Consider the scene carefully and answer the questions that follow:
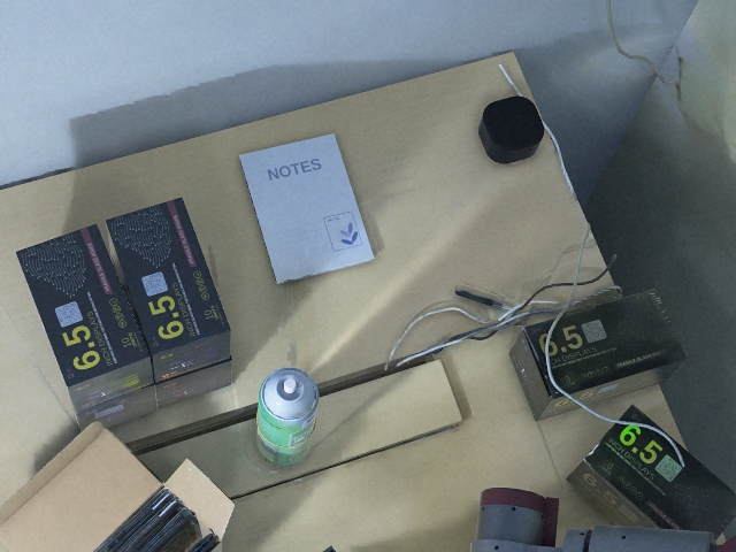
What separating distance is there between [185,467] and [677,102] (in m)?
1.032

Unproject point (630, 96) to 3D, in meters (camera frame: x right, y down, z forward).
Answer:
(0.416, -0.285, 2.396)

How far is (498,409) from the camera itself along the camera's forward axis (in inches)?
74.25

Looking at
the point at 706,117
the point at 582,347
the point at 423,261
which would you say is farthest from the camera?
the point at 706,117

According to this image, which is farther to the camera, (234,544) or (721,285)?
(721,285)

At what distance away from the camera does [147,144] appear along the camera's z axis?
197.8cm

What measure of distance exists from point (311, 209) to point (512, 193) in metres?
0.269

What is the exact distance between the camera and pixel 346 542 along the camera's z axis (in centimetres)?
180.6

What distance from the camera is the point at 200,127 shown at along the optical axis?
1.984 m

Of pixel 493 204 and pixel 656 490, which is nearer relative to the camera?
pixel 656 490

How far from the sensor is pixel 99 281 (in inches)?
66.58

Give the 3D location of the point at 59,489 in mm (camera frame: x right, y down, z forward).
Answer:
(-347, 240, 1703)

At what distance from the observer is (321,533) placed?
1808 millimetres

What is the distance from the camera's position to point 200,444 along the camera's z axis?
1.832 metres

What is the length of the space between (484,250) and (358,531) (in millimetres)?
407

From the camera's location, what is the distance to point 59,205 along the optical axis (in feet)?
6.335

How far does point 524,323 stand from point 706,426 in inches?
28.23
